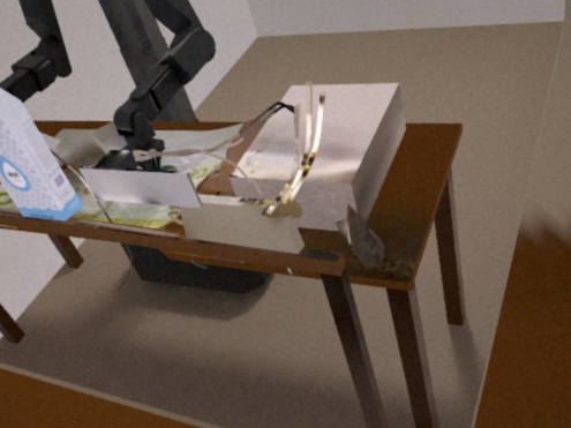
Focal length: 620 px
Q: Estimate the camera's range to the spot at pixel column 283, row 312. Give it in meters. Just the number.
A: 2.28
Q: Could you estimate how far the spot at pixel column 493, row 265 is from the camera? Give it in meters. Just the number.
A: 2.21
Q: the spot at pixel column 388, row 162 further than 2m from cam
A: No.
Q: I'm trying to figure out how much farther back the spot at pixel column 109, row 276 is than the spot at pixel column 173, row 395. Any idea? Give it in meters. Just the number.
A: 0.56
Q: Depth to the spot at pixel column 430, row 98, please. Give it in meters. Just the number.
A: 3.10
